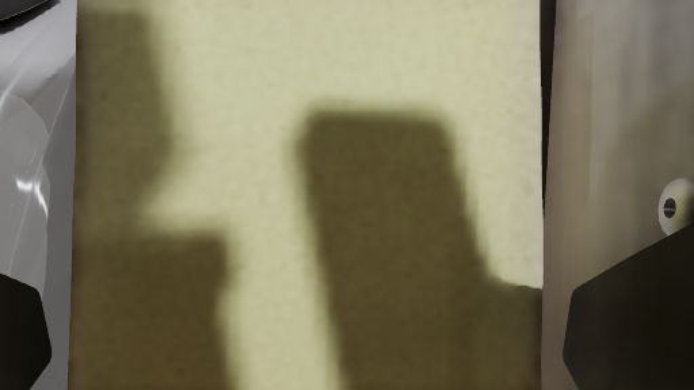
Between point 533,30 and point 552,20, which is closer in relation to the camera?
point 533,30

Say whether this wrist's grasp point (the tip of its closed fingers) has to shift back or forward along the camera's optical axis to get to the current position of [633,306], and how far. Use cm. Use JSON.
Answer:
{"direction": "back", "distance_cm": 2.0}

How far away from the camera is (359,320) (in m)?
0.086

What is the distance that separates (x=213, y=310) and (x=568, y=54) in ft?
0.257

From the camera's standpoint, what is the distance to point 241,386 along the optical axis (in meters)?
0.084

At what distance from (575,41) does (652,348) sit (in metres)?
0.065

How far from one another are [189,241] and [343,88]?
31mm

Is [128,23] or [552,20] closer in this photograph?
[128,23]

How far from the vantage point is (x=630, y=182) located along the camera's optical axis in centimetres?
8.9

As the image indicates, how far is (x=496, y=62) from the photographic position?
3.53 inches

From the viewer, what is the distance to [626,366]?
6.8 cm

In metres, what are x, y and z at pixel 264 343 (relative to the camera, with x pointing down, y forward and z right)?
(0.021, 0.085, -0.011)

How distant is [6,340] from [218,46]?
47 mm

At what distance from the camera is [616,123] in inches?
3.70

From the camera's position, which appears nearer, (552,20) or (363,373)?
(363,373)

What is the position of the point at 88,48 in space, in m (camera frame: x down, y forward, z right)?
(-0.020, 0.084, -0.036)

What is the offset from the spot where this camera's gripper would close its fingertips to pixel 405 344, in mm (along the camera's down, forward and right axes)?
(4, 0, 14)

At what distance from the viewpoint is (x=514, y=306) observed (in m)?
0.088

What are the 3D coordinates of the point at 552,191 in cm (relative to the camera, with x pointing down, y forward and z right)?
(-0.1, 11.5, 3.9)

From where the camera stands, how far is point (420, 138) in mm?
88

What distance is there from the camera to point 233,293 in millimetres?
85

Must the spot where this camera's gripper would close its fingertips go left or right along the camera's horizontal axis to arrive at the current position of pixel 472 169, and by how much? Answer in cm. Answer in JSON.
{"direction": "right", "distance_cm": 2.4}

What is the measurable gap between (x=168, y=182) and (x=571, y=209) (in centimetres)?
6.8

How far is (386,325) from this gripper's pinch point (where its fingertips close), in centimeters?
1.2
